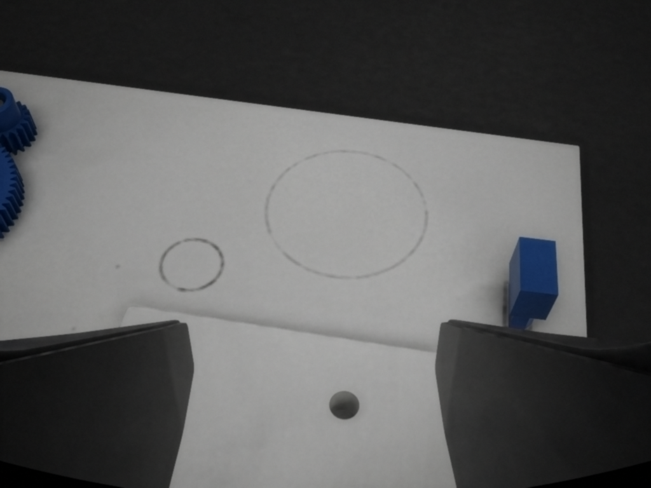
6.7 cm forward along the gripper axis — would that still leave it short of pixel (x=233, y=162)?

Yes

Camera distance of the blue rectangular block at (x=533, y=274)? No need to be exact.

Approximately 24 cm

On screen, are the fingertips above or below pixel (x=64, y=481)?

Above

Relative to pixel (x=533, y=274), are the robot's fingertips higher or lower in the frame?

Lower

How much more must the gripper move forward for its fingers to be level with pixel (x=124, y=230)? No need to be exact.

Approximately 13 cm

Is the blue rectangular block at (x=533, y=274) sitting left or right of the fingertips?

Right

